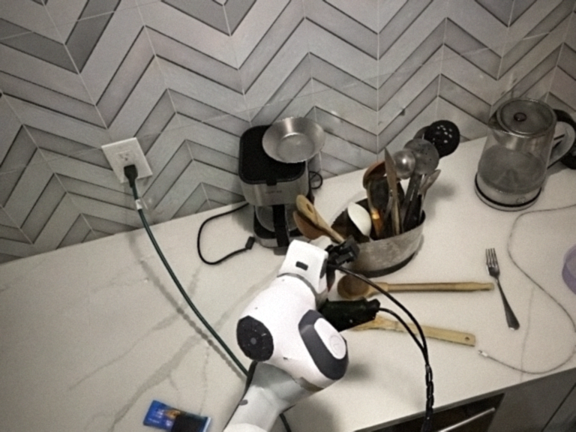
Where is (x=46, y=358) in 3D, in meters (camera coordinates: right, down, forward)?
(-0.540, 0.319, 1.310)

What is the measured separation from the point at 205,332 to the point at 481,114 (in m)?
0.87

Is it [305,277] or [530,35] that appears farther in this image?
[530,35]

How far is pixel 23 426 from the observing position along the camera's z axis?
122.2cm

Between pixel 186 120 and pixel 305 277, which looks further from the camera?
pixel 186 120

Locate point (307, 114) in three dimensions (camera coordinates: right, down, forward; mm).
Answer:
(44, -232, 1340)

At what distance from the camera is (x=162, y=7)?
41.63 inches

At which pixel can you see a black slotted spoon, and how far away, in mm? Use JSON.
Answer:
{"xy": [456, 136], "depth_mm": 1152}

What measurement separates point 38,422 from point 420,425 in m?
0.81

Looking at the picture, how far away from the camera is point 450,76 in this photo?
135.6 centimetres

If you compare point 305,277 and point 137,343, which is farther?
point 137,343

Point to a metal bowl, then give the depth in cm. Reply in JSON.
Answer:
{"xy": [281, 136], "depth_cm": 127.9}

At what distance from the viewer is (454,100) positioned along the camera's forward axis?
1420mm

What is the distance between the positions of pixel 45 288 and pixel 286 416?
26.74 inches

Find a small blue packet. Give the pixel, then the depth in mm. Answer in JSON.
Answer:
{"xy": [175, 424], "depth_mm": 1174}

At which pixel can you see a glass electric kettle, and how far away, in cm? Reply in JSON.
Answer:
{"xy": [523, 146], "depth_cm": 124.4}

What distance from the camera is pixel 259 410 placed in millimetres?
887

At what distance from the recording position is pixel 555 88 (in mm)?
1472

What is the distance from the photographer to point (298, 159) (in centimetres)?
123.6

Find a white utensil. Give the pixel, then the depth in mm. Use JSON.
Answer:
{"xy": [358, 218], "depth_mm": 1210}

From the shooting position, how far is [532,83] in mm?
1440

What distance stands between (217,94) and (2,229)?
625mm
